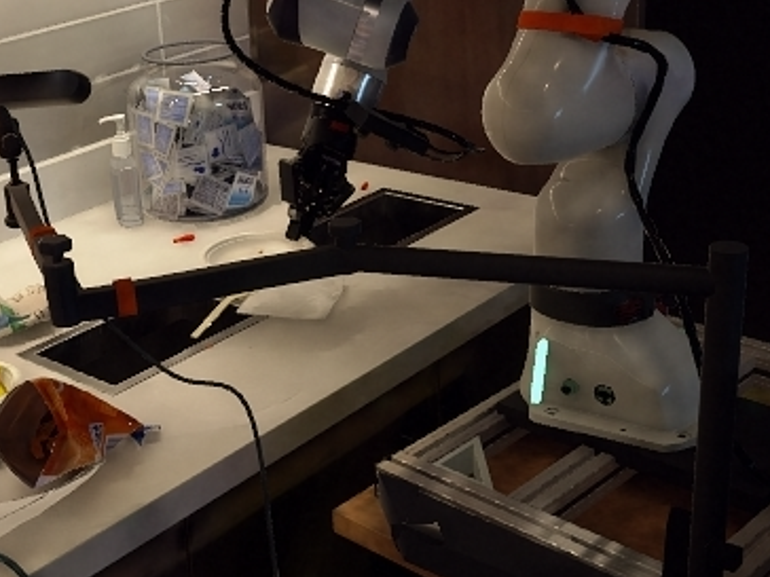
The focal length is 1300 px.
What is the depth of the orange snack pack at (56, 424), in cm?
137.0
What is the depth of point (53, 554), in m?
1.22
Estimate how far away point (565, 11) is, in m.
1.23
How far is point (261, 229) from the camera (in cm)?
199.8
